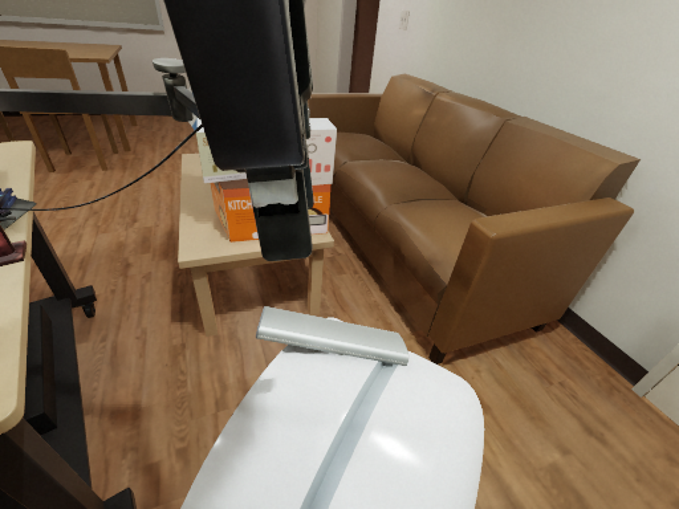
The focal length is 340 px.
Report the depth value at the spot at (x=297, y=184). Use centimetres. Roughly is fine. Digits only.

13

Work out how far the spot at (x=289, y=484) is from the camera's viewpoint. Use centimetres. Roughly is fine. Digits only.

15

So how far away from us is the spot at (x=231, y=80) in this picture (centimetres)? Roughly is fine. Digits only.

9

